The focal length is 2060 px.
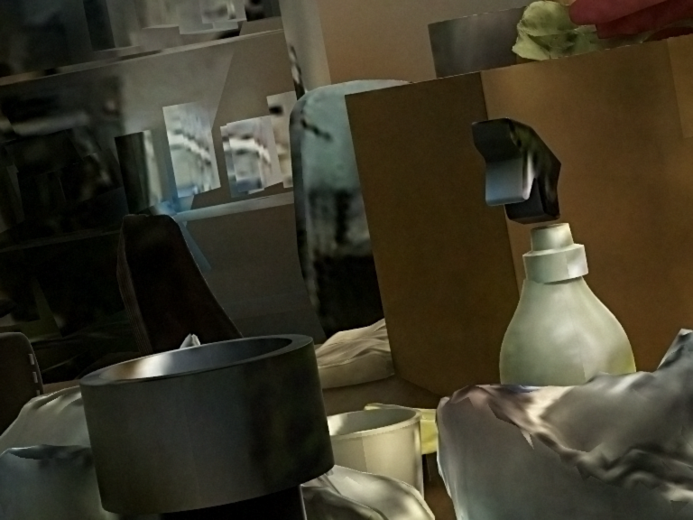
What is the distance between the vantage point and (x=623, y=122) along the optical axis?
1.410 metres

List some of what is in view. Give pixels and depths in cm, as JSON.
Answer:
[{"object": "dark cylinder", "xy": [249, 393], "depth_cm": 73.2}]

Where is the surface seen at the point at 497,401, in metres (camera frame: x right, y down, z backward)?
(0.064, 0.060, -0.877)

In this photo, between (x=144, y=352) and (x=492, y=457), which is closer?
(x=492, y=457)

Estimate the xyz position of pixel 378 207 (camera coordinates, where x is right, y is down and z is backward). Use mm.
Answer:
(28, -46, -1800)

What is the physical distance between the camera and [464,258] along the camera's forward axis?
5.025ft

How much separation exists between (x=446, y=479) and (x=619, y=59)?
1.959 ft

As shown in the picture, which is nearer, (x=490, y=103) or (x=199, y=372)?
(x=199, y=372)

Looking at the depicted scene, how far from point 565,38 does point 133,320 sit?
0.753 metres

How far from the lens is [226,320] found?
2120 millimetres

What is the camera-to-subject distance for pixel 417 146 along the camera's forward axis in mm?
1610

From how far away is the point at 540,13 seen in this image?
1554 millimetres

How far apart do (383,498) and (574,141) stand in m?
0.472

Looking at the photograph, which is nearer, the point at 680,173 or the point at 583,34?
the point at 680,173

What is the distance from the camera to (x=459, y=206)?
151.4cm

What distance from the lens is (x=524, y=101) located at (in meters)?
1.396

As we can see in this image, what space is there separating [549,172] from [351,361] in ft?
2.765

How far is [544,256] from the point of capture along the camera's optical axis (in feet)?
3.389
